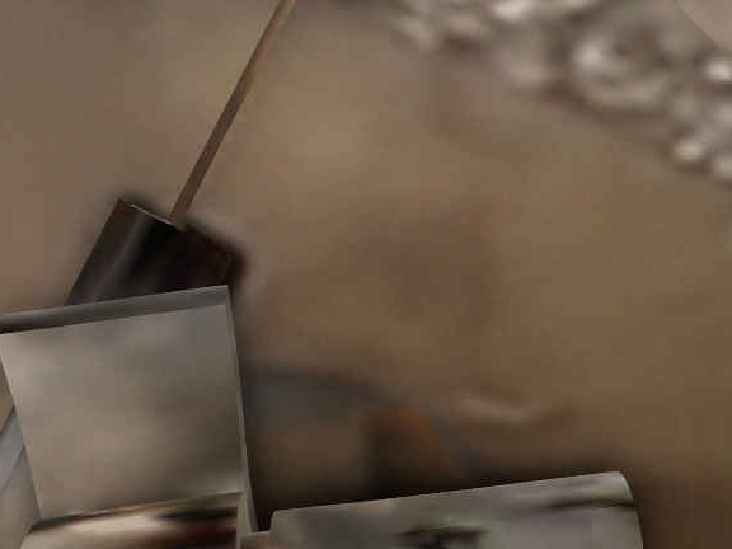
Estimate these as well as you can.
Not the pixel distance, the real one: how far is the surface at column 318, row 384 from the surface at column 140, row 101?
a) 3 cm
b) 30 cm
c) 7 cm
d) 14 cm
a
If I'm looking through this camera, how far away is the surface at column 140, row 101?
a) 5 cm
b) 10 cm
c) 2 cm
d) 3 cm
b
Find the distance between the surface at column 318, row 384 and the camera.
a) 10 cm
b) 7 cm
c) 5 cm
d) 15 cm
a
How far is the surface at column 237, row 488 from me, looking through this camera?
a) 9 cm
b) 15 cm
a
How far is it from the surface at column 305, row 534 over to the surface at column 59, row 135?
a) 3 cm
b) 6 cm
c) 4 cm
c
